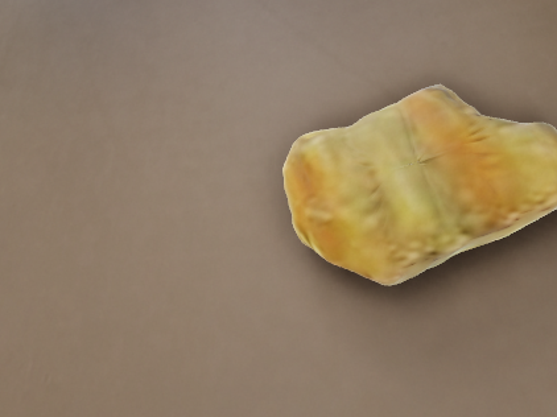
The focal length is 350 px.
**is pixel x=511, y=351 behind pixel x=37, y=384 depth-wise**
no

**Please tell me the depth of pixel x=456, y=185 as seen from the camera. Report lengths in metres. Tell me briefly.**
0.094 metres from the camera.

**Which is further off, pixel x=401, y=290 or pixel x=106, y=15? Tell me briefly.**
Pixel x=106, y=15 is farther.

**How far is pixel x=403, y=325 from pixel x=106, y=15 (metres)? Tell me briefly.**
0.223 metres or so.

**what's the real distance pixel x=272, y=333 to pixel x=511, y=351
Report lengths in metres. Tell me briefly.**
I get 0.072 metres.

